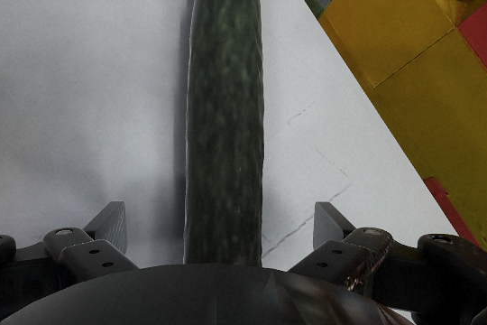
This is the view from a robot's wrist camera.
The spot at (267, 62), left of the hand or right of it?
Confirmed: right.
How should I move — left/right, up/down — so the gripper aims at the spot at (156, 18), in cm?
3.9 cm to the left and 9.9 cm up in the gripper's own frame.
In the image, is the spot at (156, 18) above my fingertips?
Yes.
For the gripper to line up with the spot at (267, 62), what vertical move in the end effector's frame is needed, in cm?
7.4 cm up.
